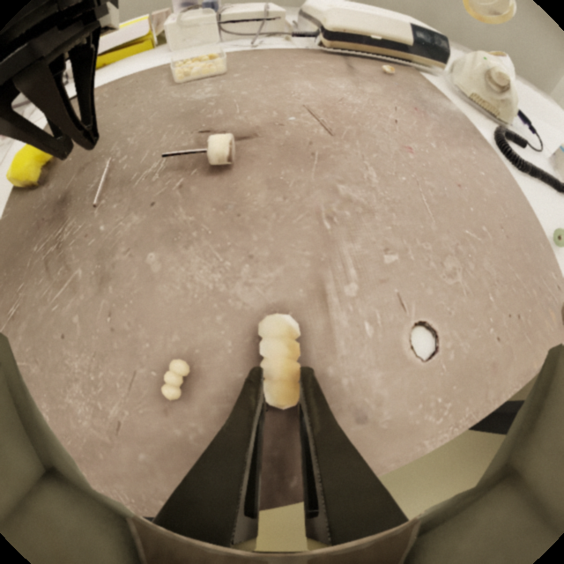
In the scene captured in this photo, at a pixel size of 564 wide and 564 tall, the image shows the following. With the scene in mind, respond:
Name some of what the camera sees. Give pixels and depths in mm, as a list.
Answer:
- black coiled handpiece cord (512, 155): 184 mm
- rounded white machine (479, 77): 197 mm
- felt polishing wheel (218, 144): 134 mm

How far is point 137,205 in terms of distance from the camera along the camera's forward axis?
0.139 m

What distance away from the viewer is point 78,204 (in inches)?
5.48

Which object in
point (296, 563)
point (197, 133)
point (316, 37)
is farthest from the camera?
point (316, 37)

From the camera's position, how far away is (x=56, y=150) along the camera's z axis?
9.8cm

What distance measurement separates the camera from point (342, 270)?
0.130m

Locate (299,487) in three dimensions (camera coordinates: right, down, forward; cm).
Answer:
(0.8, 9.3, 9.2)

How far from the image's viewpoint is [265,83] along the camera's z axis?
0.195 m

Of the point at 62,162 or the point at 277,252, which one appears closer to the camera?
the point at 277,252

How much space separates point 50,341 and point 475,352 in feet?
0.806

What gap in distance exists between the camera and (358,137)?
0.557 feet

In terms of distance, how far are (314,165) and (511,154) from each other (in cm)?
24.7

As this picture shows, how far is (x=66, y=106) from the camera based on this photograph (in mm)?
75

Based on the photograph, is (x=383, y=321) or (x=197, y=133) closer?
(x=383, y=321)

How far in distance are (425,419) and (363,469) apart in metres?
0.077

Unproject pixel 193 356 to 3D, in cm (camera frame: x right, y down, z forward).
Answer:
(-4.1, 3.4, 11.1)

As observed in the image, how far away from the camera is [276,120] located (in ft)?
0.564

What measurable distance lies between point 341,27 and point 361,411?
384mm
